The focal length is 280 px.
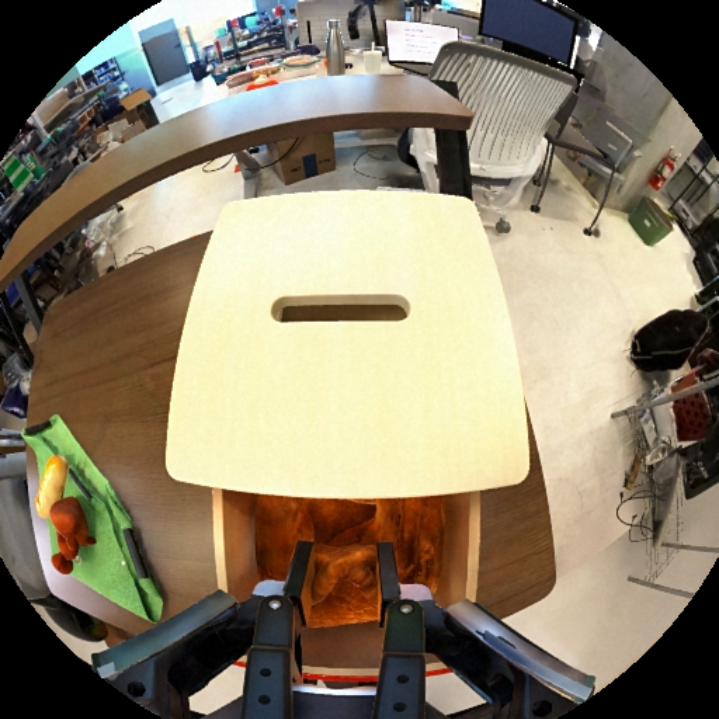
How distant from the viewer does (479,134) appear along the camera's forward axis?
0.561m

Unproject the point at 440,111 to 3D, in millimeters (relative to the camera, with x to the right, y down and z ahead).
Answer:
(64, -196, 156)

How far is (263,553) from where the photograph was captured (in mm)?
116

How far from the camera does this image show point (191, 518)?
0.178 m

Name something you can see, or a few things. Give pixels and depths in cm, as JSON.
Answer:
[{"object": "green cloth", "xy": [128, 577], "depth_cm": 14.3}, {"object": "yellow bread roll", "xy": [58, 468], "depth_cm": 15.7}, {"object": "wooden box", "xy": [355, 403], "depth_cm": 10.0}, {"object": "reddish-brown plush toy", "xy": [75, 503], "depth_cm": 14.9}]

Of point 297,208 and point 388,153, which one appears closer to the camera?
point 297,208

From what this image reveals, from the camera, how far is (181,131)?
16.3cm

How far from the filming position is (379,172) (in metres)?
1.308

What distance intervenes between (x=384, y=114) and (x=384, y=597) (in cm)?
27.8

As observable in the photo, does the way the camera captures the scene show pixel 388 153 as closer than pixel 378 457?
No

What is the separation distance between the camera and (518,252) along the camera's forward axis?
3.734ft

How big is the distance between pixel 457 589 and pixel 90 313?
454 mm

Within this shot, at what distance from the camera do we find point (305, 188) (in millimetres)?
1262

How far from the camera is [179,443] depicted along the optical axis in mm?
95

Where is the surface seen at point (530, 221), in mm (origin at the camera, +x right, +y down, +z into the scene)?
(931, -754, 1217)

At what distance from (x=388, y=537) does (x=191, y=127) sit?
344 millimetres

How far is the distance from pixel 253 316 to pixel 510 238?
1438mm

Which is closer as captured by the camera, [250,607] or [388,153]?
[250,607]
